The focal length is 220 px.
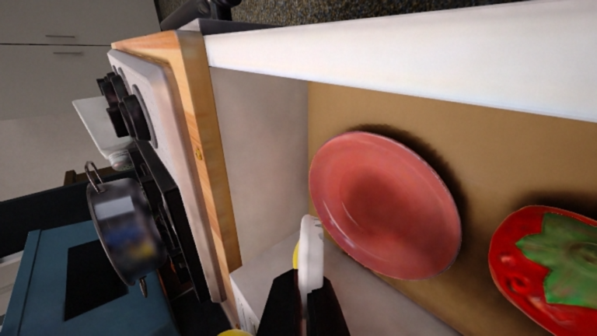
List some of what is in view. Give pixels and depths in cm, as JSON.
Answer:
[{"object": "red plate", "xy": [384, 230], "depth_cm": 14.3}, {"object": "silver metal pot", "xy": [127, 243], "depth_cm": 16.2}, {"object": "black stove knob", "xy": [132, 110], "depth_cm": 15.3}, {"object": "white fried egg", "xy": [310, 236], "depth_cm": 9.9}]

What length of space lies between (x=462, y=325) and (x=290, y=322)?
0.396ft

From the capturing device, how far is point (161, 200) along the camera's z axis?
177mm

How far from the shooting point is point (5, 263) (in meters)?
0.315

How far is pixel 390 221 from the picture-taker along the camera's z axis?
13.7 centimetres

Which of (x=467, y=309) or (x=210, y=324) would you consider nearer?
(x=467, y=309)

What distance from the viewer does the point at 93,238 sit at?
11.86 inches

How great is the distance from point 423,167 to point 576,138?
1.81 inches

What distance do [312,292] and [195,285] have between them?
0.500 feet

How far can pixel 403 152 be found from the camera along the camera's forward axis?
10.8cm

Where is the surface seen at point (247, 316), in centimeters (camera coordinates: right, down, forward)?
(-3.8, 11.1, 16.4)

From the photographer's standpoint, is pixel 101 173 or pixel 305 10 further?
pixel 101 173

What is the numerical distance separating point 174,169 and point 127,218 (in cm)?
6.7

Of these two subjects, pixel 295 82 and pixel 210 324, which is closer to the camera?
pixel 295 82

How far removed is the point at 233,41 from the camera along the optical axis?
0.084m

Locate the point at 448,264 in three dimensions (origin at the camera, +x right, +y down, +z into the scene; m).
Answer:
(0.075, 0.048, 0.109)

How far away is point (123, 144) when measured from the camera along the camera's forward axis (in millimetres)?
226

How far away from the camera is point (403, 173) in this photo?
0.383 feet
